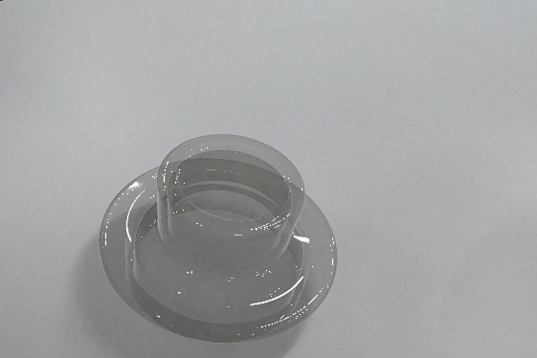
Prompt: Tell me if the clear jar lid would slide into a 3 centimeters opening without touching the sides. Return a boolean.
Response: False

Prompt: What's the range from the camera to the clear jar lid? Roughly is fine.
Response: 26 centimeters

